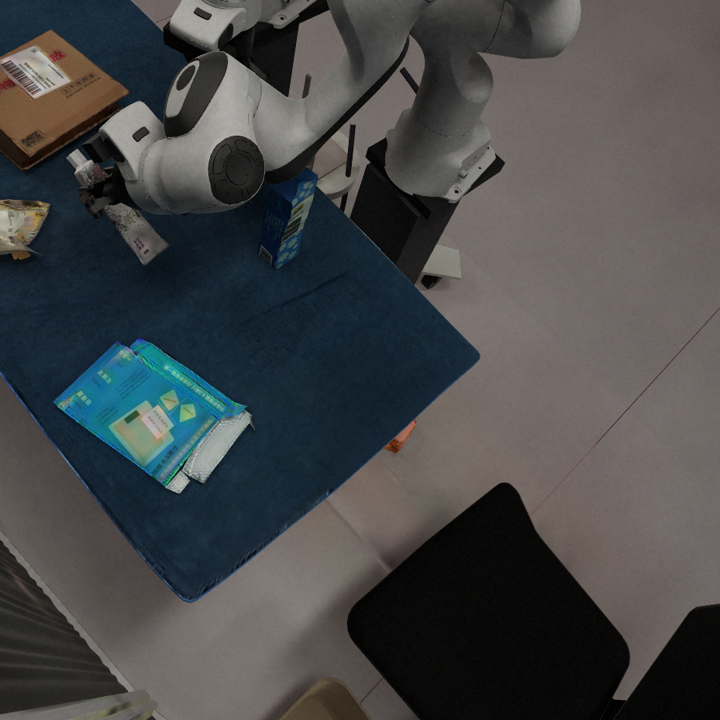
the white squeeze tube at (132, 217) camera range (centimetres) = 97.8
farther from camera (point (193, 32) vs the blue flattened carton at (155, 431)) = blue flattened carton at (155, 431)
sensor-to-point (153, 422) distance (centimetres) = 97.6
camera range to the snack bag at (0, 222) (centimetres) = 101.1
